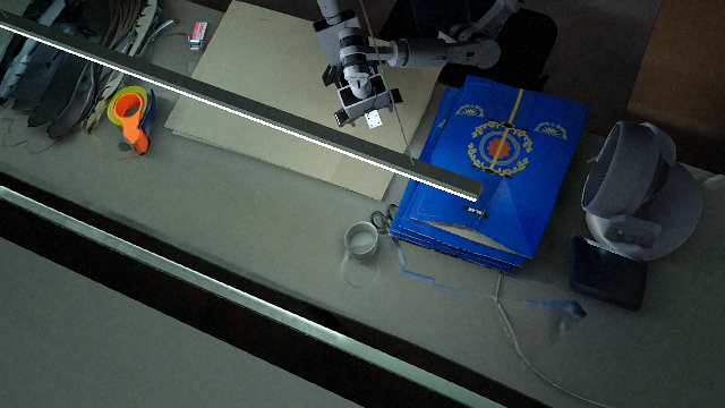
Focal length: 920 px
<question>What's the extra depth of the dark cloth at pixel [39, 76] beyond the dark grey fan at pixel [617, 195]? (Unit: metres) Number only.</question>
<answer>0.67</answer>
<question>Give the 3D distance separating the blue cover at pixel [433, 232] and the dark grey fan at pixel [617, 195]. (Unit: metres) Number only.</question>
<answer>0.42</answer>
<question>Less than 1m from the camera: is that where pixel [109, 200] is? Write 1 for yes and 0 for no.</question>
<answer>0</answer>
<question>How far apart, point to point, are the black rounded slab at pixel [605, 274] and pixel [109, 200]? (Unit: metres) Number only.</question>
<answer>1.20</answer>
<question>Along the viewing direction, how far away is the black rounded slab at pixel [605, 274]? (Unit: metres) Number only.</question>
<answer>1.92</answer>
